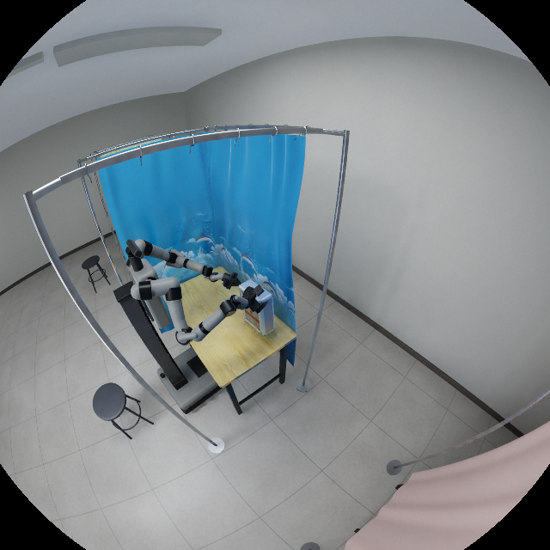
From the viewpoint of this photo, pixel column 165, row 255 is 4.4 feet away.
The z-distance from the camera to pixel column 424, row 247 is 5.2 feet.
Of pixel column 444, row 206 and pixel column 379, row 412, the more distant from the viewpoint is pixel column 379, row 412.
